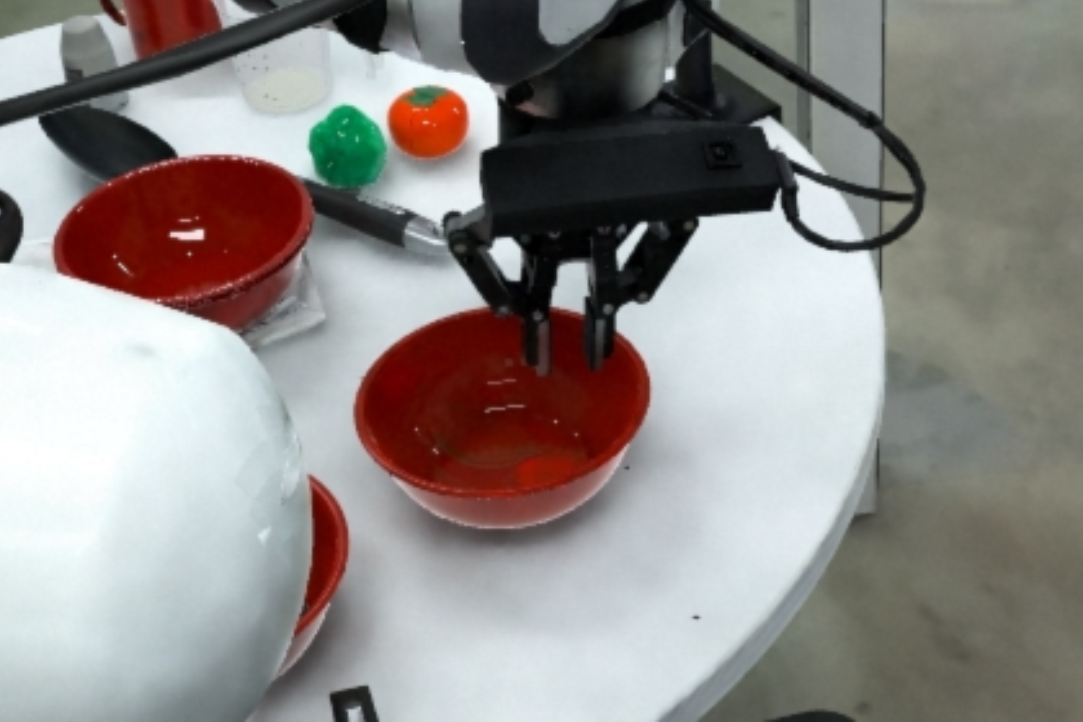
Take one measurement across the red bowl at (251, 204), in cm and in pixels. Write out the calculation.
Real size ≈ 16.2 cm
Edges: (54, 255), (311, 204)
Size in pixels = √((311 - 54)² + (255 - 204)²) = 262 px
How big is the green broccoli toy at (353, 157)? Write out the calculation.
Real size ≈ 5.7 cm
Edges: (317, 121), (376, 180)
Size in pixels = √((376 - 317)² + (180 - 121)²) = 83 px
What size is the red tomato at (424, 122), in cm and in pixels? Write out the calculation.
Real size ≈ 5.7 cm
Edges: (387, 122), (469, 122)
Size in pixels = 469 - 387 = 82 px
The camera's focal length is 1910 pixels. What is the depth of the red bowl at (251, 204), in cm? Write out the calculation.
Distance = focal length · real size / size in pixels = 1910 · 16.2 / 262 = 118.1 cm
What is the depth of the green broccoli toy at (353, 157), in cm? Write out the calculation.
Distance = focal length · real size / size in pixels = 1910 · 5.7 / 83 = 131.2 cm
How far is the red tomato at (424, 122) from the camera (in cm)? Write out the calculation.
Distance = focal length · real size / size in pixels = 1910 · 5.7 / 82 = 132.8 cm
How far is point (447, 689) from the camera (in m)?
0.951
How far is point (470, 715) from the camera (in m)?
0.936
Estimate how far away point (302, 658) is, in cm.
97.6
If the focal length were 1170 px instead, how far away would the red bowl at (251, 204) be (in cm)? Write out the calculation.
Distance = focal length · real size / size in pixels = 1170 · 16.2 / 262 = 72.3 cm
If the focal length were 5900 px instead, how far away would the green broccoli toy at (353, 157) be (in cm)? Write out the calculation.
Distance = focal length · real size / size in pixels = 5900 · 5.7 / 83 = 405.2 cm
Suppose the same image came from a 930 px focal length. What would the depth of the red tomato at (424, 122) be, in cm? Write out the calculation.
Distance = focal length · real size / size in pixels = 930 · 5.7 / 82 = 64.6 cm
